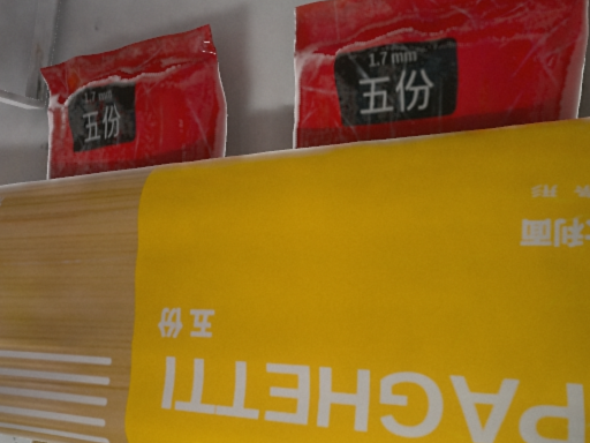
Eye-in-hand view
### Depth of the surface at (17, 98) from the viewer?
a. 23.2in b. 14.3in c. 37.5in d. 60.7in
b.

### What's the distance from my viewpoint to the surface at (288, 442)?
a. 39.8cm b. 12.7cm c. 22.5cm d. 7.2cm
c.

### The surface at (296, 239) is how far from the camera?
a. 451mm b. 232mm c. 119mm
b.

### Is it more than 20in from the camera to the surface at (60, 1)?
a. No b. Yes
a.

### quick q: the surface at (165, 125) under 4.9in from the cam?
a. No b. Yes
a.

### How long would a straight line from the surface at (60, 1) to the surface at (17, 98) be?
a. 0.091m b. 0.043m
b.

